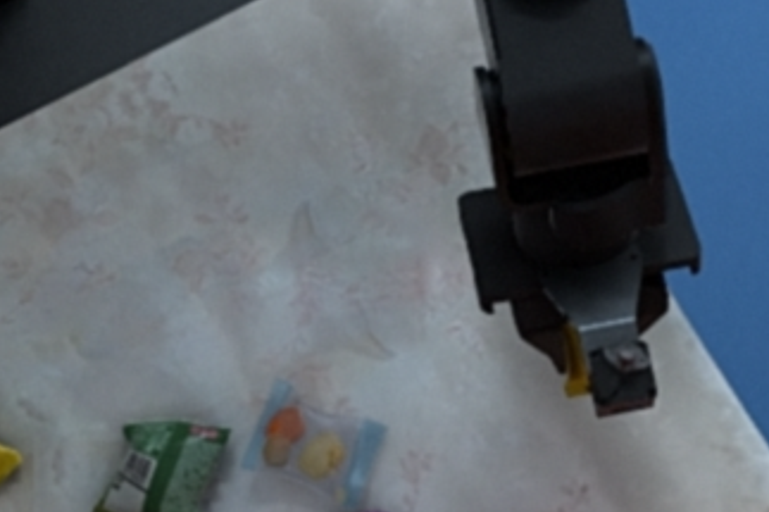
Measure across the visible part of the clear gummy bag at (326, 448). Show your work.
Physical span ≈ 6.4 cm
Endpoints: (257, 421), (370, 466)
Span in pixels = √((370 − 257)² + (466 − 421)²) = 122 px
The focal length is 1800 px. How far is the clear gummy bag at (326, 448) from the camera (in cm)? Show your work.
Depth = focal length × physical span / span in pixels = 1800 × 6.4 / 122 = 94.4 cm
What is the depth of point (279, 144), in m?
1.01
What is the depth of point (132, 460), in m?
0.92
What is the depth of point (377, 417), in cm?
95.8
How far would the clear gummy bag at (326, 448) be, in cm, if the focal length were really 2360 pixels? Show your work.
Depth = focal length × physical span / span in pixels = 2360 × 6.4 / 122 = 123.8 cm
